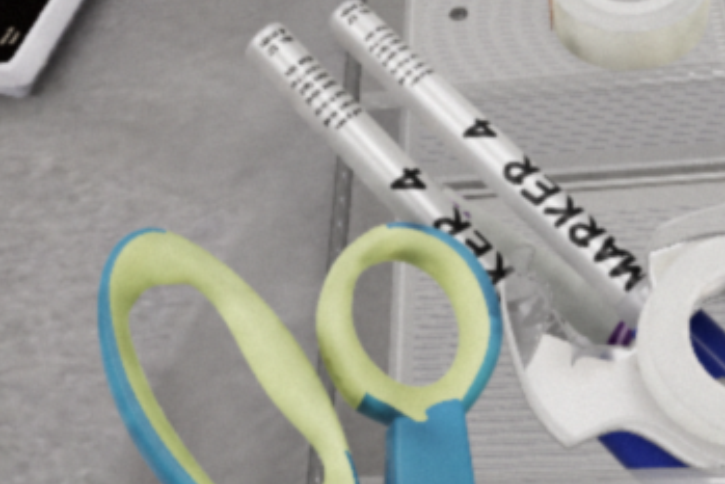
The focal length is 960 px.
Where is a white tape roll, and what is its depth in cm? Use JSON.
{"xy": [576, 13], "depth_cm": 31.9}
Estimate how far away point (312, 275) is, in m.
0.30
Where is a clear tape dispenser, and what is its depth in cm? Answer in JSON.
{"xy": [701, 258], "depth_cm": 20.9}
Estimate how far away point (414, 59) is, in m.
0.26
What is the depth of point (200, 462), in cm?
26.8
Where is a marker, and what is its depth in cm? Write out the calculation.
Position in the image: (323, 90)
Edges: (363, 182), (400, 147)
Apparent size = sqrt((400 - 363)**2 + (182 - 147)**2) = 51 px
Actual size ~ 1.3 cm
Depth = focal length * actual size / apparent size = 960 * 1.3 / 51 = 24.5 cm
